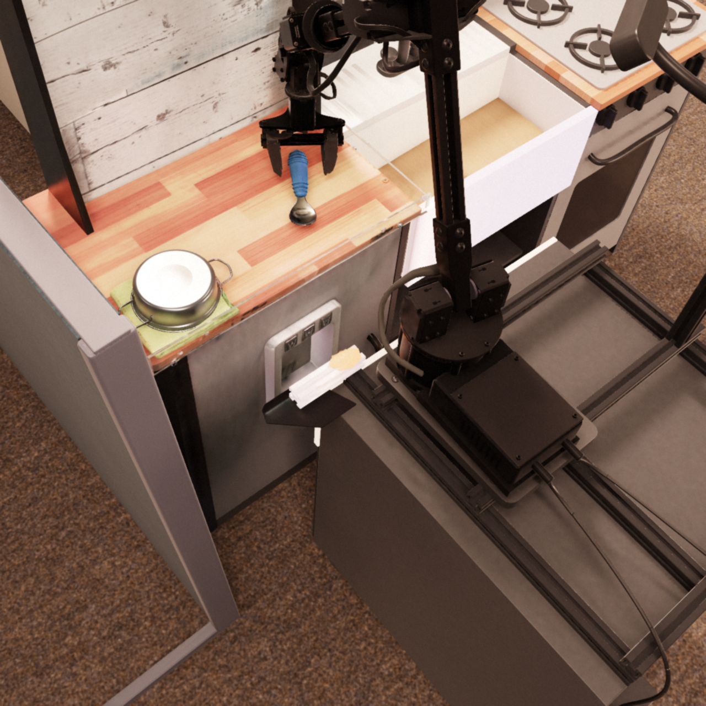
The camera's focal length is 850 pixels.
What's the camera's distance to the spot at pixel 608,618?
~0.81 m
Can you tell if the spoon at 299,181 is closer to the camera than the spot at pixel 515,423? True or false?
False
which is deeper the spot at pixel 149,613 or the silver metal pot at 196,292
The spot at pixel 149,613
